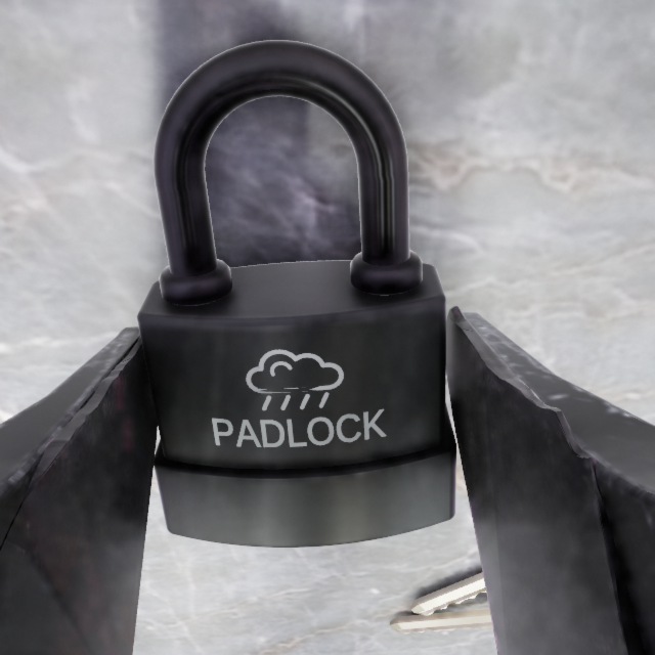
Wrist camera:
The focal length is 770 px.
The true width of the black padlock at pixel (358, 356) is 5.2 cm.
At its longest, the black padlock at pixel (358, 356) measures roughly 8.8 cm.
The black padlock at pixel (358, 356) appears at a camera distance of 12.9 cm.
